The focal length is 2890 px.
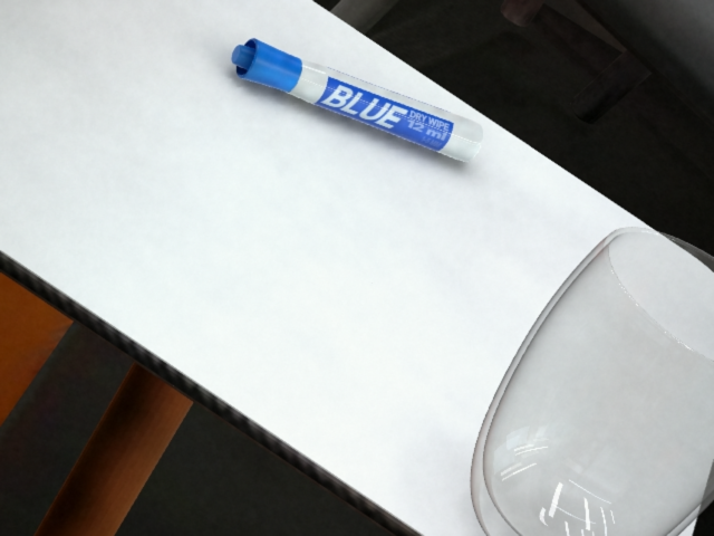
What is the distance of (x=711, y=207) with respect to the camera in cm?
313.8

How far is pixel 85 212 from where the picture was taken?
1.064m

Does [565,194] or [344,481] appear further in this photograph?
[565,194]

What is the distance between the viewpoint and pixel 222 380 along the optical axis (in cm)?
102.0

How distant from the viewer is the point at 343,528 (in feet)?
7.303

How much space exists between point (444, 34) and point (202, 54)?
1921 mm

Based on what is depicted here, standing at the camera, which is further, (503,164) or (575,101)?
(575,101)

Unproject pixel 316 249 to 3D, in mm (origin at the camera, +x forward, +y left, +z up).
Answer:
(1137, 16, 7)

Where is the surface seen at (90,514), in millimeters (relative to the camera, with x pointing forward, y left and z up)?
(1415, 130, -120)

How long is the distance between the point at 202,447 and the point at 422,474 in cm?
118.3

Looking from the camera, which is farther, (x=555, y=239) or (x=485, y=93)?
(x=485, y=93)

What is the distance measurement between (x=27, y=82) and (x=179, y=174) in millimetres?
69

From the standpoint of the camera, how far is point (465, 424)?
1.087m

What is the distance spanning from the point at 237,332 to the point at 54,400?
1123mm

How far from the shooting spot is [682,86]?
2.465m

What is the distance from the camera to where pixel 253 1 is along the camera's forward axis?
1.297 metres

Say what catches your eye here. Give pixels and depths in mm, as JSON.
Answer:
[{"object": "marker", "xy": [314, 82], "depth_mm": 1228}]

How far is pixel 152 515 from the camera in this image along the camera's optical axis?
2105mm
